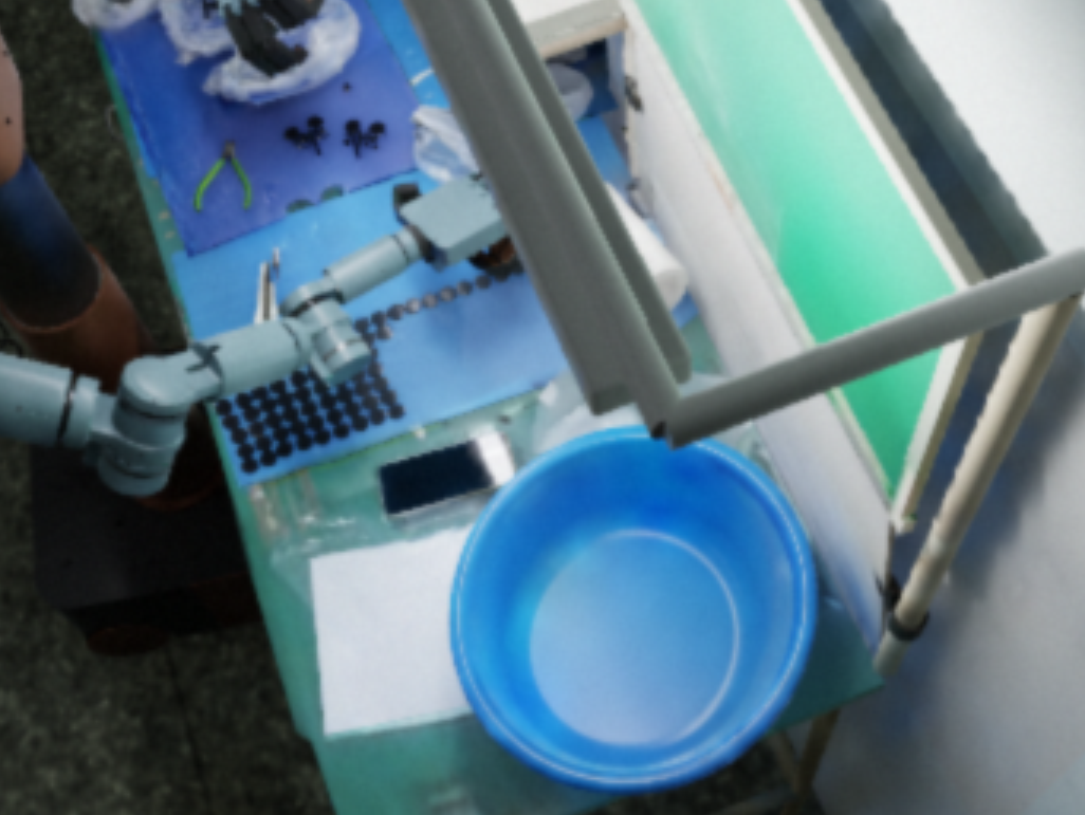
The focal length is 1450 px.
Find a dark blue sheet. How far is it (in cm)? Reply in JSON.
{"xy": [166, 125], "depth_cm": 203.3}
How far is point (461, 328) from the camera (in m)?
1.85
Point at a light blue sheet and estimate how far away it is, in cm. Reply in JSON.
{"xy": [433, 353], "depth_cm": 184.0}
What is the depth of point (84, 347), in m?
2.04
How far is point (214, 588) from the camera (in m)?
2.47
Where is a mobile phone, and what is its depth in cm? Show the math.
Pixel: (404, 480)
Edge pixels: (381, 494), (513, 456)
Size in the image = sqrt((513 - 381)^2 + (494 - 456)^2) = 137 px
Physical size ≈ 16.6 cm
Distance = focal length * physical size / size in the image = 1450 * 16.6 / 137 = 175.7 cm
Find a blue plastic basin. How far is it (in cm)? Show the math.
Pixel: (578, 654)
Edge pixels: (454, 577), (811, 645)
Size in the image = sqrt((811 - 454)^2 + (645 - 577)^2) = 363 px
Physical size ≈ 38.0 cm
Distance = focal length * physical size / size in the image = 1450 * 38.0 / 363 = 151.8 cm
